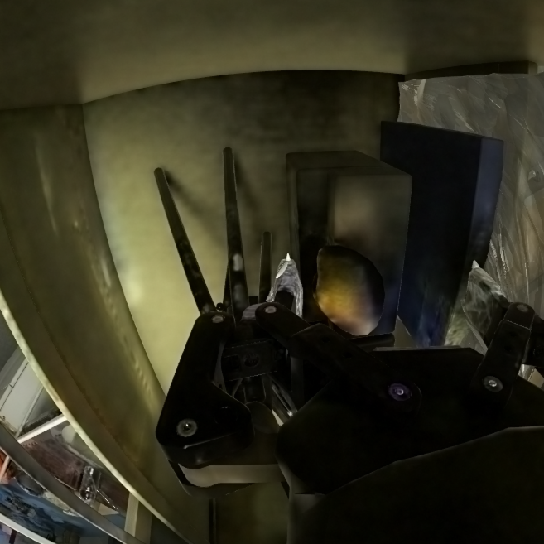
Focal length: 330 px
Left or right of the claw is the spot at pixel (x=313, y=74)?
Left
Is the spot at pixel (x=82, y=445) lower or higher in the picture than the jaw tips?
Lower
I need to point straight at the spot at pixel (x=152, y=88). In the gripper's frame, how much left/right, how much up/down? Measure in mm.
187 millimeters left / 127 millimeters up
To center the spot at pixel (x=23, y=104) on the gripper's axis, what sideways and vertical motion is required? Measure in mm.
233 millimeters left / 120 millimeters up
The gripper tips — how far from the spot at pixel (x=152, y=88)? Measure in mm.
262 millimeters
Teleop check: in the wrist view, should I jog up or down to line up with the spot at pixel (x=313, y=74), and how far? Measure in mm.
130 millimeters up
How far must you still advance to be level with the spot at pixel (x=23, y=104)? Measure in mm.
12 millimeters
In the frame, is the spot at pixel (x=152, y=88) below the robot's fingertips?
No
